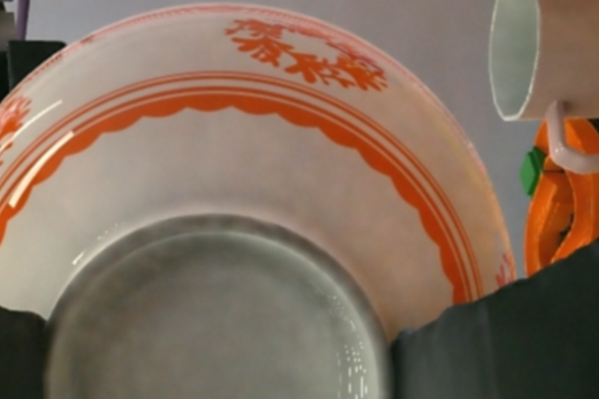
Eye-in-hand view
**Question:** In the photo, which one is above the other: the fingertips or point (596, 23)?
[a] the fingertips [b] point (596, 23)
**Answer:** [b] point (596, 23)

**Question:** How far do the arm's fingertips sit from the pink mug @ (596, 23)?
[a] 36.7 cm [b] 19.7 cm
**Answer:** [a] 36.7 cm

